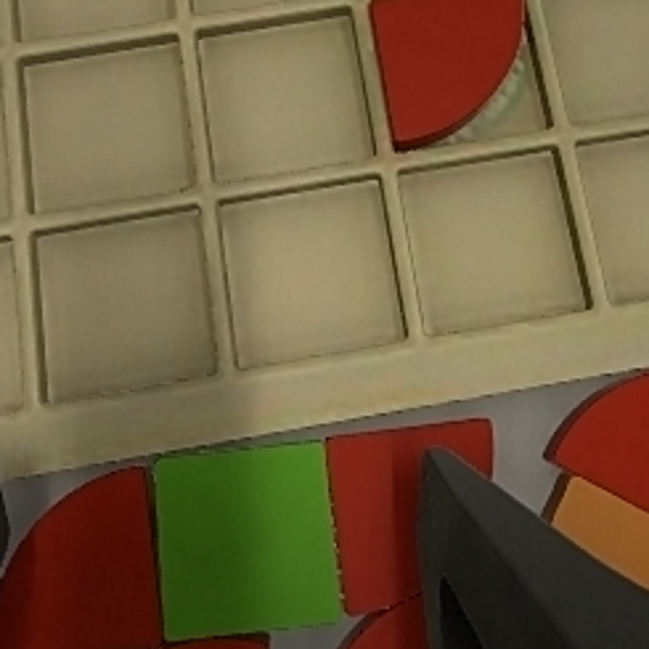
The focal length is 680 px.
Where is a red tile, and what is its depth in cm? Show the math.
Location: (96, 544)
Edge pixels: (3, 574), (158, 563)
Size in pixels = √((158 − 3)² + (574 − 563)²) = 155 px
Physical size ≈ 2.2 cm
Distance = focal length × physical size / size in pixels = 680 × 2.2 / 155 = 9.7 cm
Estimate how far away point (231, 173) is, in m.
0.107
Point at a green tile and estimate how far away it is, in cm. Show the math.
Location: (263, 531)
Edge pixels: (235, 448), (254, 632)
Size in pixels = √((254 − 235)² + (632 − 448)²) = 185 px
Physical size ≈ 2.5 cm
Distance = focal length × physical size / size in pixels = 680 × 2.5 / 185 = 9.2 cm
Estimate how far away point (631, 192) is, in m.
0.107
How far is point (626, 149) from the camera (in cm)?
10.8
